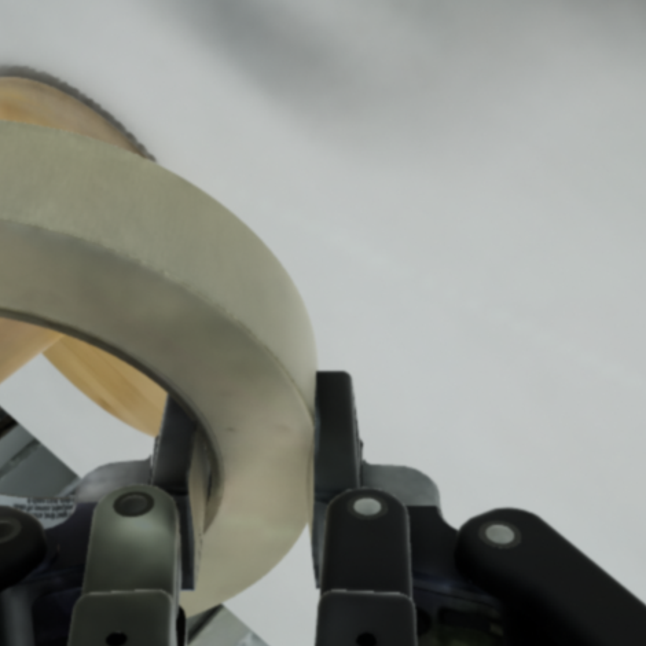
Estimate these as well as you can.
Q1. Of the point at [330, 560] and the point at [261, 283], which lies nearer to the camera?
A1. point at [330, 560]

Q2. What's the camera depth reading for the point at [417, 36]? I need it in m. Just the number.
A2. 0.24

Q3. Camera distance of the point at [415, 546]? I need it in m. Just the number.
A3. 0.15

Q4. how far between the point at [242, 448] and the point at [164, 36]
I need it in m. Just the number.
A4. 0.16

